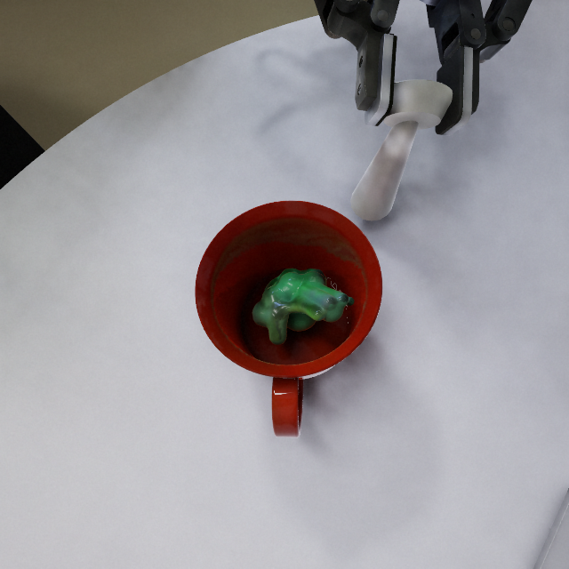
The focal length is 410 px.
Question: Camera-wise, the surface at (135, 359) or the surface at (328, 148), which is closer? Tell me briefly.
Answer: Closer: the surface at (135, 359)

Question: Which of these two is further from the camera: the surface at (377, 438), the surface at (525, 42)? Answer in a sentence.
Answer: The surface at (525, 42) is more distant.

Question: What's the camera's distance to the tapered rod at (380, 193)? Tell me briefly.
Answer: Somewhere near 25.0 centimetres.

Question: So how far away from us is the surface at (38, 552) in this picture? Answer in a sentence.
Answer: I'd say 22.9 centimetres.

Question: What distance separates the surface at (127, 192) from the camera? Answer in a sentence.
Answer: It's about 31.1 centimetres away.

